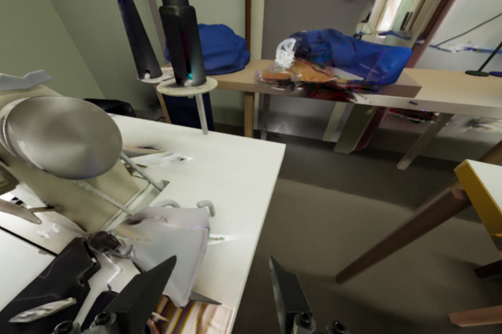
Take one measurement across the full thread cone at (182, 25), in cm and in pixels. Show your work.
Real size ≈ 5.2 cm
Edge pixels: (163, 30), (197, 22)
Size in the image = sqrt((197 - 163)^2 + (30 - 22)^2) = 35 px
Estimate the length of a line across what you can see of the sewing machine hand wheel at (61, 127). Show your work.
Real size ≈ 7.1 cm
Edge pixels: (46, 173), (71, 97)
Size in the image = sqrt((71 - 46)^2 + (173 - 97)^2) = 80 px
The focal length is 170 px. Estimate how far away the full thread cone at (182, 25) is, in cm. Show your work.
Depth = focal length * real size / size in the image = 170 * 5.2 / 35 = 25.3 cm
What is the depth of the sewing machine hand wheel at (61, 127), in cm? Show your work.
Depth = focal length * real size / size in the image = 170 * 7.1 / 80 = 15.1 cm
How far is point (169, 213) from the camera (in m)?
0.24
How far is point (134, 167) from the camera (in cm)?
27.3
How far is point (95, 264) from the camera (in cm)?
23.0
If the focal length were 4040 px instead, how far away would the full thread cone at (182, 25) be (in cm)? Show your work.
Depth = focal length * real size / size in the image = 4040 * 5.2 / 35 = 600.2 cm
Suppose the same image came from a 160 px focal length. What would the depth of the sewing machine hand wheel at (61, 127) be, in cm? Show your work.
Depth = focal length * real size / size in the image = 160 * 7.1 / 80 = 14.2 cm
